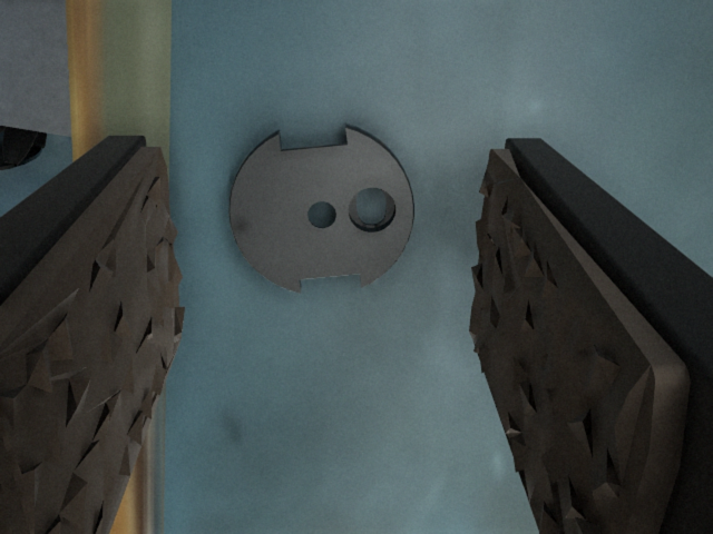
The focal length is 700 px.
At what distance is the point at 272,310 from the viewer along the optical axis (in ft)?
0.333

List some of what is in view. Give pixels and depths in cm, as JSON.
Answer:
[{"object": "notched disc", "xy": [263, 200], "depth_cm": 9.1}]

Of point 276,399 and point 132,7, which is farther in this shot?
point 276,399

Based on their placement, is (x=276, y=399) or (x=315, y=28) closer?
(x=315, y=28)

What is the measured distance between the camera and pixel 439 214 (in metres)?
0.096

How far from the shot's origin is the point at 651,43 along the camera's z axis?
0.284 ft

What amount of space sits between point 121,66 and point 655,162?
7.0 cm

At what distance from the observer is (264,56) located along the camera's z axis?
0.282 ft

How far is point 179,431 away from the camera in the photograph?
11.1cm

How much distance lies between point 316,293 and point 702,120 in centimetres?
5.6

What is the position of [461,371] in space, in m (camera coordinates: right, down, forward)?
(0.016, 0.016, 0.107)

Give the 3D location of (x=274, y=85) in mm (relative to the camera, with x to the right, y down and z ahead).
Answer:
(-10, -23, 88)

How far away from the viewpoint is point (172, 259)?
0.081 meters

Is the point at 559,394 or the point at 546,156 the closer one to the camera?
the point at 559,394

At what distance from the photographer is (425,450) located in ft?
0.372

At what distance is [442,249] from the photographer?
0.321ft

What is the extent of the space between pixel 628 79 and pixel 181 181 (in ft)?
0.194
